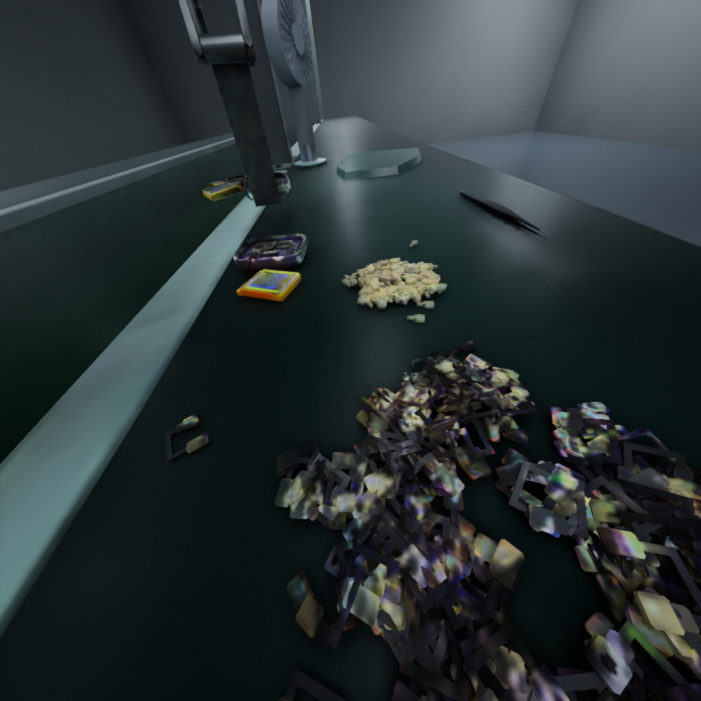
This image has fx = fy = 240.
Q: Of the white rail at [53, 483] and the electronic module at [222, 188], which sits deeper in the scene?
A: The electronic module.
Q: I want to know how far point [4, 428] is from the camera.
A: About 117 mm.
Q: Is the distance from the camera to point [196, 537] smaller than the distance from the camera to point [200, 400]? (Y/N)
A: Y.
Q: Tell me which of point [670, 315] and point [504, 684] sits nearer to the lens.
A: Point [504, 684].
